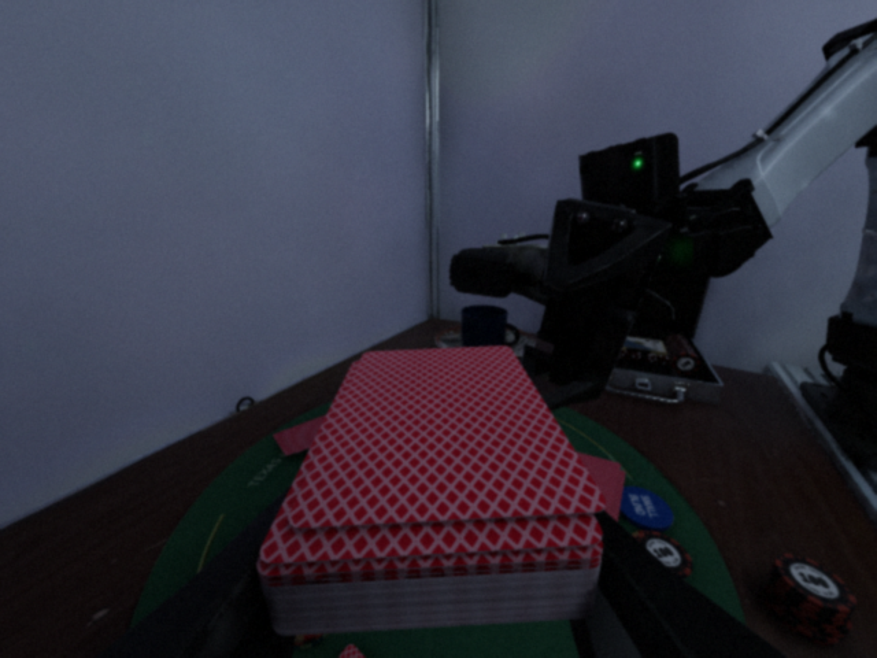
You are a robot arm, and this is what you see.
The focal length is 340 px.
Along the approach axis only, how far from the fingertips to the blue round blind button?
(1) 5cm (2) 9cm (3) 15cm (4) 3cm
Answer:
3
The blue round blind button: left or right of the hand?
(1) left (2) right
Answer:
2
If I'm the end effector, what's the offset to the poker chip near (822, 595) from my fingertips?
(1) 26cm right, 18cm up, 5cm forward (2) 26cm left, 18cm up, 5cm forward (3) 26cm right, 18cm down, 5cm forward (4) 26cm left, 18cm down, 5cm forward
Answer:
3
